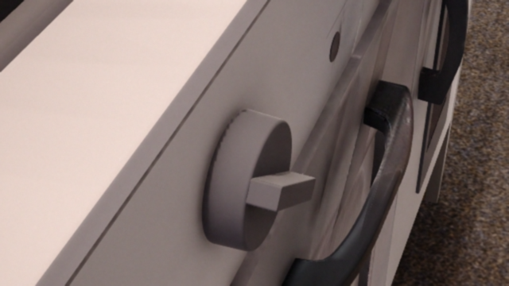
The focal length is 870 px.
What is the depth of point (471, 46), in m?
1.16
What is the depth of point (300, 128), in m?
0.31
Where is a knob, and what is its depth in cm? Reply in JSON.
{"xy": [262, 169], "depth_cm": 23.2}
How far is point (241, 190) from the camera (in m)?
0.23
